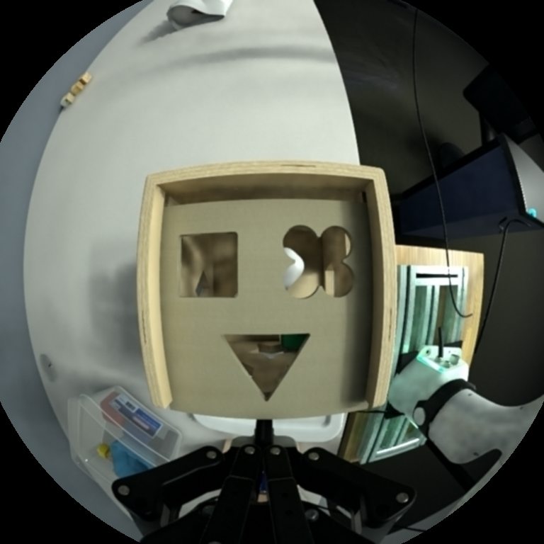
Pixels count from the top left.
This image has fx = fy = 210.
[request] How far must I translate sideways so my jaws align with the clear plastic storage bin at (x=159, y=437)?
[reply] Left 16.6 centimeters
[request] How far must I translate sideways so my jaws align with the surface at (x=120, y=366)?
[reply] Left 24.6 centimeters
[request] How far must I translate sideways so my jaws align with the surface at (x=129, y=158)?
[reply] Left 22.8 centimeters
[request] How far must I translate sideways so my jaws align with the surface at (x=440, y=273)?
[reply] Right 36.7 centimeters
[request] Say whether I should move up or down, in my camera's view, to point at the clear plastic storage bin at (x=159, y=437).
[reply] Down
[request] In gripper-forward terms, how far away is the clear plastic storage bin at (x=159, y=437) from the tips?
[reply] 8.9 centimeters
